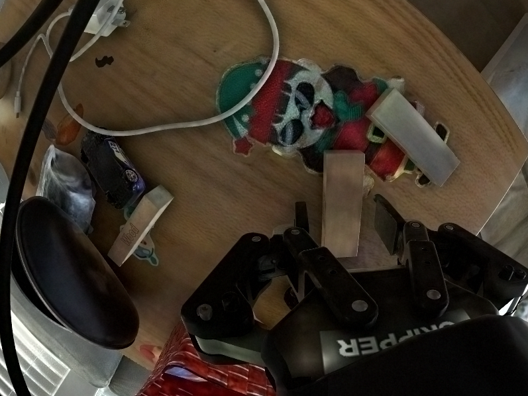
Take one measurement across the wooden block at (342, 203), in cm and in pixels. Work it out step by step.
Physical size ~ 2.6 cm
Opposite edges: (322, 203), (361, 203)
Apparent size = 361 - 322 = 39 px
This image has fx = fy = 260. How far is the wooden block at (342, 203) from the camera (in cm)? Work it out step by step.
Distance = focal length * physical size / apparent size = 260 * 2.6 / 39 = 17.3 cm
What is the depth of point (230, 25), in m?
0.15
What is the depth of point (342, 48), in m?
0.15
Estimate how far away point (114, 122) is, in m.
0.16
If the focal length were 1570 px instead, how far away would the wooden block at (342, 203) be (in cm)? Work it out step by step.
Distance = focal length * physical size / apparent size = 1570 * 2.6 / 39 = 104.7 cm
